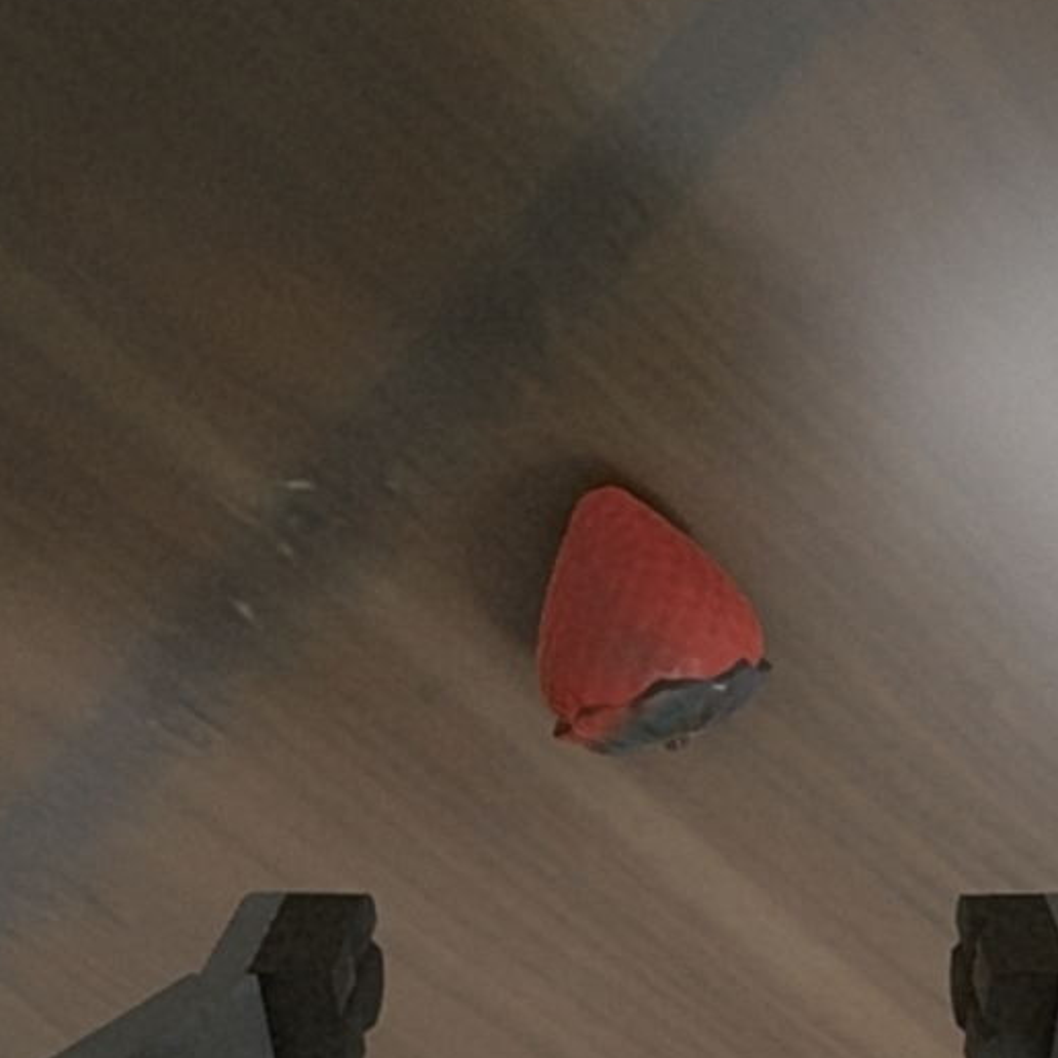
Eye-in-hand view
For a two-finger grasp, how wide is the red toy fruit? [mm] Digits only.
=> 43
